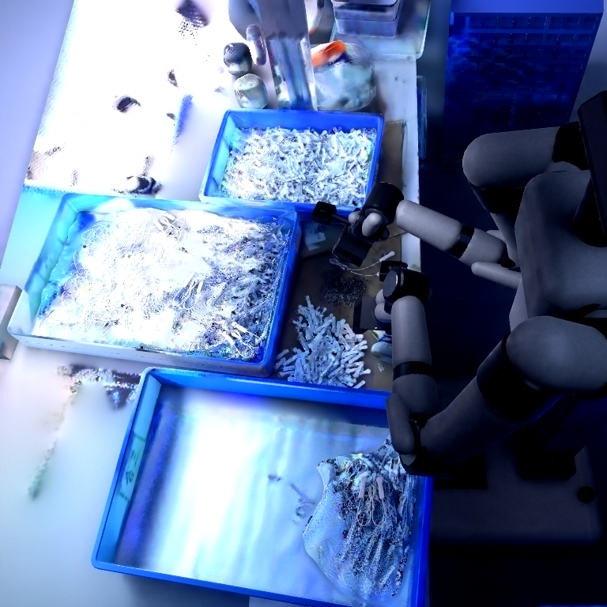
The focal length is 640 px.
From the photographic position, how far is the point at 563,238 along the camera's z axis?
78.3 centimetres

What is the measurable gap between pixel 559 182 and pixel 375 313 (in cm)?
44.8

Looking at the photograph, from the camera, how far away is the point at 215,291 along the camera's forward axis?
1.472 m

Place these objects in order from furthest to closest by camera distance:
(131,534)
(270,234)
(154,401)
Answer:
(270,234) > (154,401) > (131,534)

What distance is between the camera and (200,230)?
5.133 feet

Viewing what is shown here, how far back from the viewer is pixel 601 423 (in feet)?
4.434

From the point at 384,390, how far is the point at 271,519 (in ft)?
1.162

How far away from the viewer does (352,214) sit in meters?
1.237

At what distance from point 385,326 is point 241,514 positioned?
477 mm

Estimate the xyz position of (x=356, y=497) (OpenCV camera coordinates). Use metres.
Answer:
(0.101, 0.369, 1.226)

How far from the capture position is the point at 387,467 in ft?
4.163

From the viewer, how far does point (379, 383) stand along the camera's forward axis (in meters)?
1.386

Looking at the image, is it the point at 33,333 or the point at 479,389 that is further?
the point at 33,333

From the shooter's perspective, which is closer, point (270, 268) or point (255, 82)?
point (270, 268)

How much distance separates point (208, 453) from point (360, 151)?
2.633ft

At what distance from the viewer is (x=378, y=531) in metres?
1.218

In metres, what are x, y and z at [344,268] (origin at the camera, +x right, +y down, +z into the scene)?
(0.098, -0.083, 1.525)

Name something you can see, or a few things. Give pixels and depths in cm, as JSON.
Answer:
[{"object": "plastic bag", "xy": [352, 81], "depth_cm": 167.9}, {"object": "blue bin", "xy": [43, 269], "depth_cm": 159.6}]
